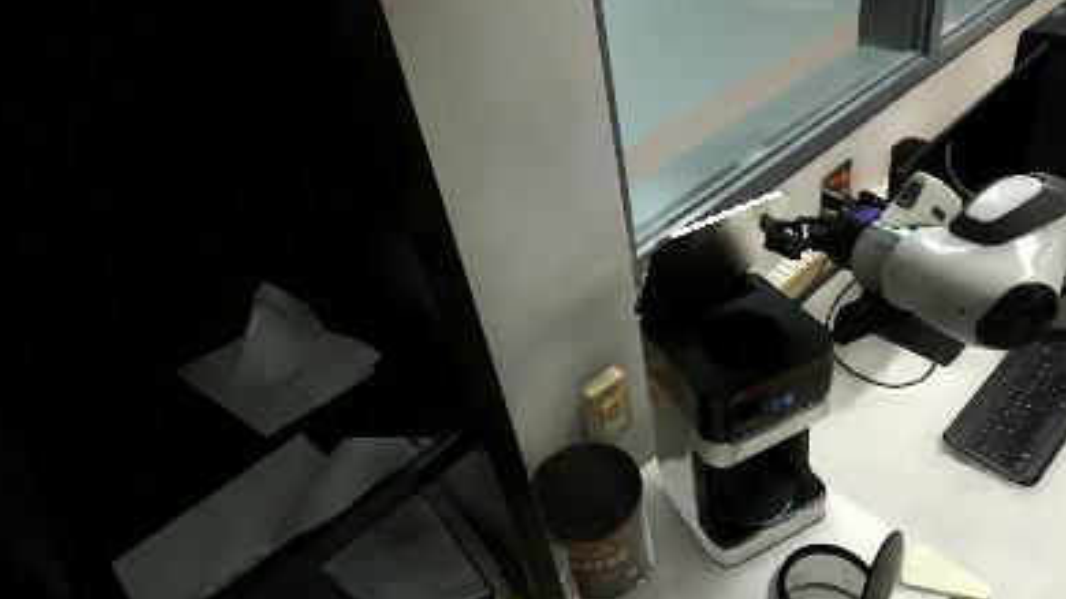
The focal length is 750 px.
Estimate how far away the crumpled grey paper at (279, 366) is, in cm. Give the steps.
True span ≈ 12.2 cm
Edge pixels: (241, 420), (316, 314)
Apparent span = sqrt((316 - 241)^2 + (420 - 314)^2) = 130 px
Depth = focal length * true span / apparent span = 750 * 12.2 / 130 = 70.4 cm
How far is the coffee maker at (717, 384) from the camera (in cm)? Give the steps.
True span ≈ 26.2 cm
Edge pixels: (648, 394), (833, 368)
Apparent span = sqrt((833 - 648)^2 + (394 - 368)^2) = 187 px
Depth = focal length * true span / apparent span = 750 * 26.2 / 187 = 105.1 cm
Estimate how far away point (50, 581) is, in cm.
49.2
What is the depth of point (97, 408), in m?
0.678
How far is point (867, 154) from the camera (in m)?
1.754
